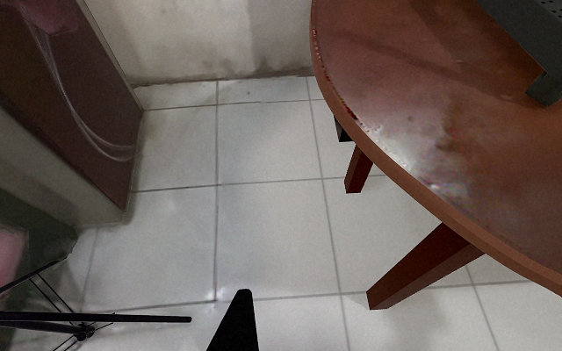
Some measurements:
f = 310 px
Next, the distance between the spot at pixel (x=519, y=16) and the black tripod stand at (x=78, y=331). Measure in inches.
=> 37.4 inches
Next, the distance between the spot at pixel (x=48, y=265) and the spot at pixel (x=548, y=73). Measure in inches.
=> 38.3 inches
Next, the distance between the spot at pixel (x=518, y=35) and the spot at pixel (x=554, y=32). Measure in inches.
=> 1.3 inches
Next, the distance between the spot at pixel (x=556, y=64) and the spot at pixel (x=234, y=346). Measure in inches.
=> 12.4 inches
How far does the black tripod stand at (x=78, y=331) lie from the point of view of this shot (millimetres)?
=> 711 millimetres
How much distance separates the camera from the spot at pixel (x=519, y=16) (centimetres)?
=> 27.0 centimetres
